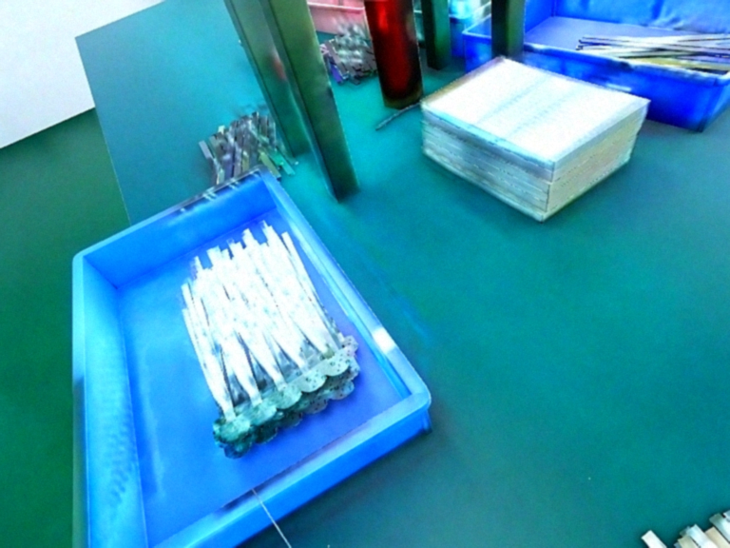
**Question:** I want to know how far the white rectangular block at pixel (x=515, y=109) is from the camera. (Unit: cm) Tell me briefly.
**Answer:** It's roughly 54.6 centimeters from the lens.

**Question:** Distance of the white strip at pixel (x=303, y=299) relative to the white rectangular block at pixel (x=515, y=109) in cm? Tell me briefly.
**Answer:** Best guess: 36.6 centimeters.

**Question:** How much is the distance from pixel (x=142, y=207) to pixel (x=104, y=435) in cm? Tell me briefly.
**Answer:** I'd say 48.1 centimeters.

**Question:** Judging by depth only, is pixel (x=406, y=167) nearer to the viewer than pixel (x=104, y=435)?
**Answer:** no

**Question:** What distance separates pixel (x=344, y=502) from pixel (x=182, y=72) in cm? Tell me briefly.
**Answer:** roughly 124.0 centimeters

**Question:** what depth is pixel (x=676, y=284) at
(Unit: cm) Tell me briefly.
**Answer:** Close to 43.4 centimeters.

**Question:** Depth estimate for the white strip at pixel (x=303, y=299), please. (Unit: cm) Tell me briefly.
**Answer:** Its depth is about 48.9 centimeters.

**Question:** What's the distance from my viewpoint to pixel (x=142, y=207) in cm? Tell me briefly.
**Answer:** 76.9 centimeters.

